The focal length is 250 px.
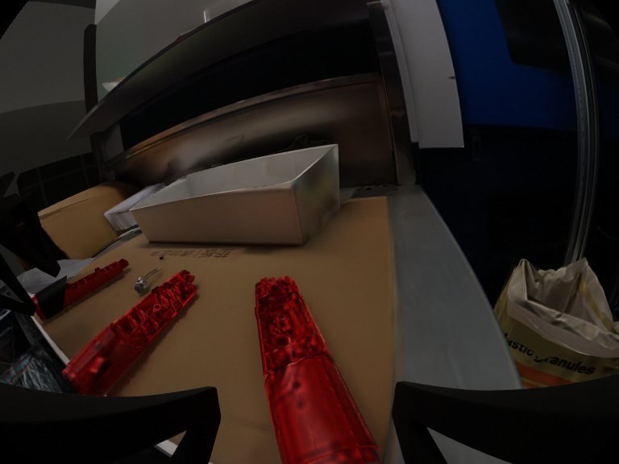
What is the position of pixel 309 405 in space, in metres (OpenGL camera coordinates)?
(0.000, -0.061, -0.074)

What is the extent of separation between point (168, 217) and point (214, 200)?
122 millimetres

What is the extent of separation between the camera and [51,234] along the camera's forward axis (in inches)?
13.64

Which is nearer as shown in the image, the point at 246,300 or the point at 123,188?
the point at 246,300

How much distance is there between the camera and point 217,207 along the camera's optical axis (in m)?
0.30

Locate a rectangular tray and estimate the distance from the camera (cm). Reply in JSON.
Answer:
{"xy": [192, 212], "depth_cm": 32.6}

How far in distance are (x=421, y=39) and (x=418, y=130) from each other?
0.22m

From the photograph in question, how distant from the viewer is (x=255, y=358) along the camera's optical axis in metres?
0.14

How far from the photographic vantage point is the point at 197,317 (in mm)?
188

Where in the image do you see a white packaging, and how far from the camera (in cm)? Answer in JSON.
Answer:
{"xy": [125, 204], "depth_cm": 54.8}

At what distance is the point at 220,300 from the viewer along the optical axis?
20.9 centimetres

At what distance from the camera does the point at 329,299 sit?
7.42 inches

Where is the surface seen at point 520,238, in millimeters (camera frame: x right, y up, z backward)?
(869, -25, -780)

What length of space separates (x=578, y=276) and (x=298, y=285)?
26.47 inches

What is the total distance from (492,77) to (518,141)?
179mm

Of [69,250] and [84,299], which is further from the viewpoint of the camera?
[69,250]

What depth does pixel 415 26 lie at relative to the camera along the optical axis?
1.281 ft

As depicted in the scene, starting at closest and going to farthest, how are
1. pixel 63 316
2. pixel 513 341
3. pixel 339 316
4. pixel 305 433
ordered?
pixel 305 433 < pixel 339 316 < pixel 63 316 < pixel 513 341

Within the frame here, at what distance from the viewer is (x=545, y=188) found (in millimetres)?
474
